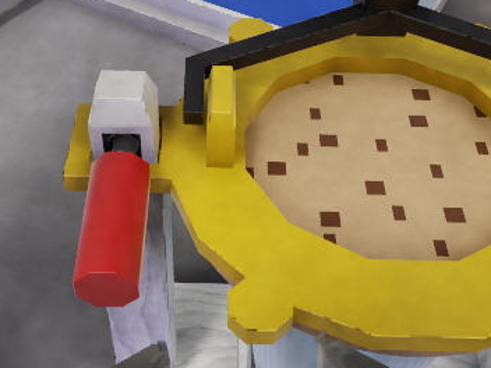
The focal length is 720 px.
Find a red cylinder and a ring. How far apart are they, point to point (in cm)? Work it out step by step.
Red cylinder: pixel (99, 251), depth ~ 15.4 cm
Ring: pixel (424, 311), depth ~ 15.5 cm
Difference across the image ~ 7.1 cm
Depth difference = 15.5 - 15.4 = 0.1 cm
Total distance = sqrt(difference across the image**2 + depth difference**2) = sqrt(7.1**2 + 0.1**2) = 7.1 cm
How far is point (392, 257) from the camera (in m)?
0.172
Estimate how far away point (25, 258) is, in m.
0.321
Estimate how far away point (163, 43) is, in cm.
43.4
